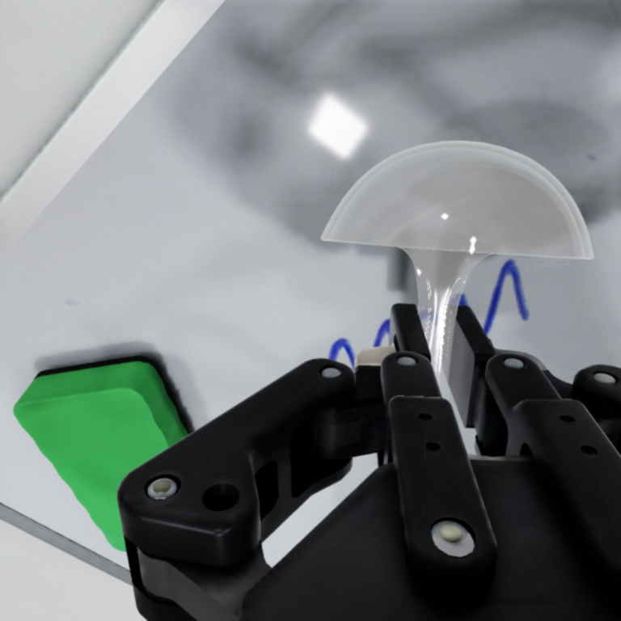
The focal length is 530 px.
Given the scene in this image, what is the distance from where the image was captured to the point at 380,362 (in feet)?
0.451

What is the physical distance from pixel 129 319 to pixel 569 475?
17.0 cm

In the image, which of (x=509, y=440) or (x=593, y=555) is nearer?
(x=593, y=555)

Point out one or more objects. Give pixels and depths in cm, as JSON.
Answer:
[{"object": "clear spoon", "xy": [484, 194], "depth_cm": 10.1}]

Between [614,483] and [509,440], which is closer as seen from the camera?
[614,483]

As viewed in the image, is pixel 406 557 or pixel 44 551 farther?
pixel 44 551

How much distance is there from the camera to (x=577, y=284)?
0.193m

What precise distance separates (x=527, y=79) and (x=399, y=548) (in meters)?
0.137

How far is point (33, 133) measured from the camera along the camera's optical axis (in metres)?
0.182

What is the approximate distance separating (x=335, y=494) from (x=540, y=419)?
0.618 feet

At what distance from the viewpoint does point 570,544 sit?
0.078 meters

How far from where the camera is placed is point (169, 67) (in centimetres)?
15.6

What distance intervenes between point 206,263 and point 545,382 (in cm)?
12.3

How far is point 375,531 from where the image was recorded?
81 millimetres

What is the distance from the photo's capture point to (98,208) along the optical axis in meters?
0.182

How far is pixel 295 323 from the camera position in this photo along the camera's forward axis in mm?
208

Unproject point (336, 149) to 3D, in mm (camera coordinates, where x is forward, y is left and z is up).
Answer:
(168, -8, 51)

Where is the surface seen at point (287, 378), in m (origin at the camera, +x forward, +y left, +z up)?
(0.118, 0.005, -0.015)
